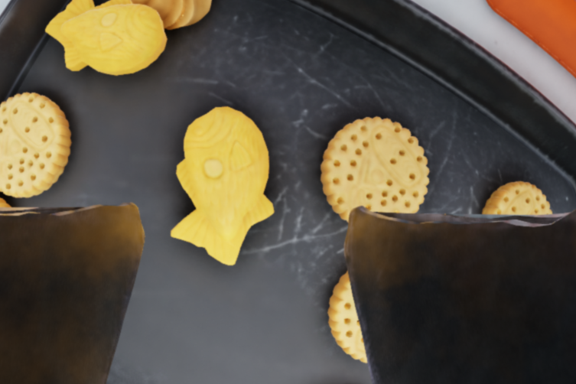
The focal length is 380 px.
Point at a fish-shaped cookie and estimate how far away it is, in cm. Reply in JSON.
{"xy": [236, 178], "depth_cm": 13.9}
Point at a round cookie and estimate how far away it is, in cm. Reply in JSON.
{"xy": [388, 171], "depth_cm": 15.0}
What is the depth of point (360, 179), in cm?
14.9
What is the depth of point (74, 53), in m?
0.15
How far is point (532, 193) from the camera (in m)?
0.15
